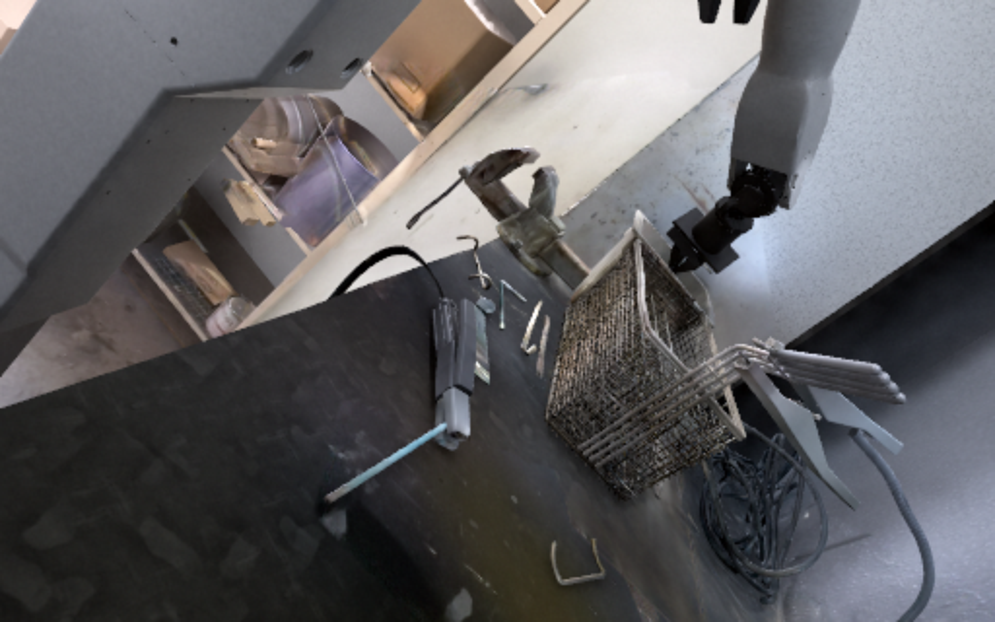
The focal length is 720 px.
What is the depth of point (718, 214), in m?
1.02
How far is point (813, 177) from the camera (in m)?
1.15
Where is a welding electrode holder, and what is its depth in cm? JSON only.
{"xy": [451, 393], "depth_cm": 60.0}
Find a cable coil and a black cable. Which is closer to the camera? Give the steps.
Cable coil: at (727, 457), depth ~ 100.9 cm
Black cable: at (387, 249), depth ~ 78.3 cm
Comparison: 78.3 < 100.9
Answer: black cable
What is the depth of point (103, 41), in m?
0.68
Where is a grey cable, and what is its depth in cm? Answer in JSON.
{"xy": [926, 584], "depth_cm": 72.3}
